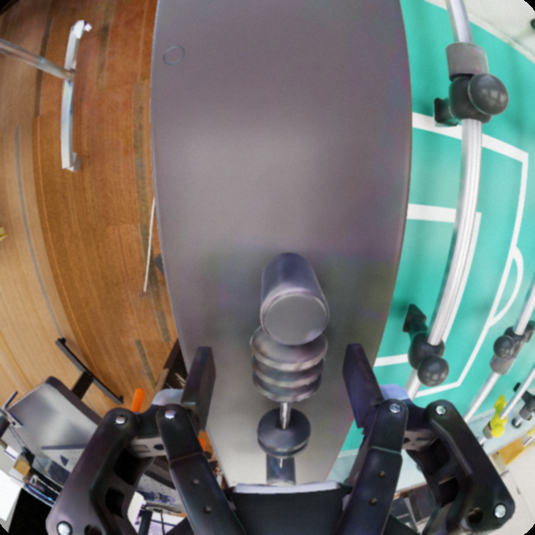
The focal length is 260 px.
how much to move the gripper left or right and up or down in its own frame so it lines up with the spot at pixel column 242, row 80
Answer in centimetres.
1.6 left; 12.8 up
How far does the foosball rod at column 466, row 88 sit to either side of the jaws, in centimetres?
12.2 right
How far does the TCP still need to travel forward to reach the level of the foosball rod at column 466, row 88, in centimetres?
3.5
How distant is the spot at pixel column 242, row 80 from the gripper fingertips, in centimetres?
12.9
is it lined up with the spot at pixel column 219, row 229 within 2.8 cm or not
No
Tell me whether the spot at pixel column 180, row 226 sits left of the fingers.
Yes
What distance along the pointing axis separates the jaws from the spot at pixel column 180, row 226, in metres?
0.006
